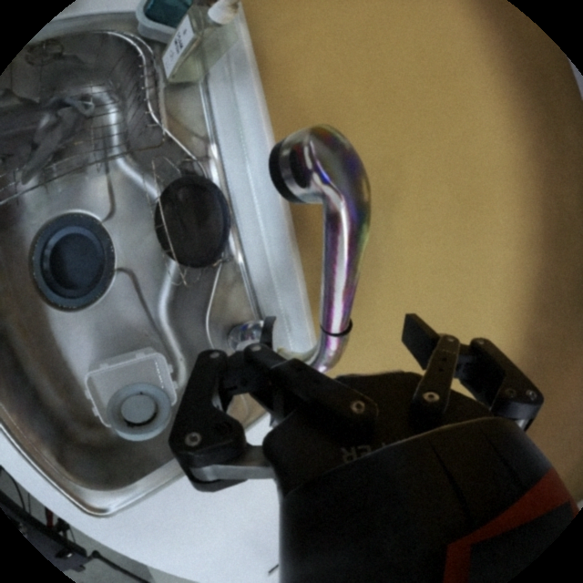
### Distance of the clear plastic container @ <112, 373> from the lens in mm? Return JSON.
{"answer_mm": 418}

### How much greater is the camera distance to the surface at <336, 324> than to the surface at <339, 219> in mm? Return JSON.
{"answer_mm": 54}

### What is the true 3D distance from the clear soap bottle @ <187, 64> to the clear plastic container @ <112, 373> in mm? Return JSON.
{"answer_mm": 582}

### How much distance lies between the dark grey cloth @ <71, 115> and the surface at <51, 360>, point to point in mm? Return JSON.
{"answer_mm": 452}

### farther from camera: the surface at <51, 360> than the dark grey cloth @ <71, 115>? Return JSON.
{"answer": true}

